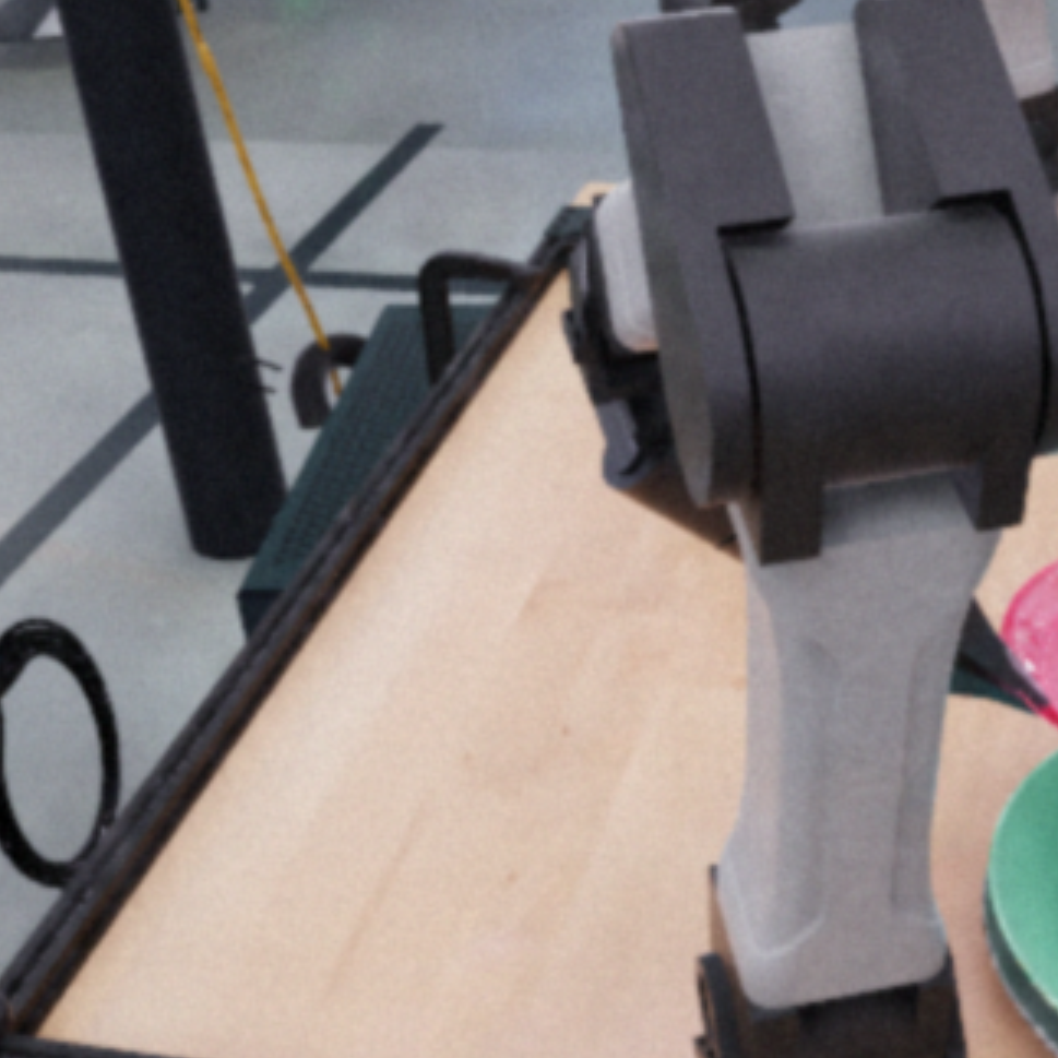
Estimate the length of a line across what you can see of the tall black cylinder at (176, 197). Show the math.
Real size ≈ 14.8 cm
Endpoints: (108, 214), (219, 187)
Apparent size = √((219 - 108)² + (214 - 187)²) = 114 px
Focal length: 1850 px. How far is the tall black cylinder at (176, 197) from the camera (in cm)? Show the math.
Distance from the camera = focal length · real size / apparent size = 1850 · 14.8 / 114 = 240.2 cm
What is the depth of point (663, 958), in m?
0.82
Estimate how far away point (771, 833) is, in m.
0.54
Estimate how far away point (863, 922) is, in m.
0.56
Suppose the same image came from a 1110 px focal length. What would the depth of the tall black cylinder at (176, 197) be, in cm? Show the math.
Distance from the camera = focal length · real size / apparent size = 1110 · 14.8 / 114 = 144.1 cm
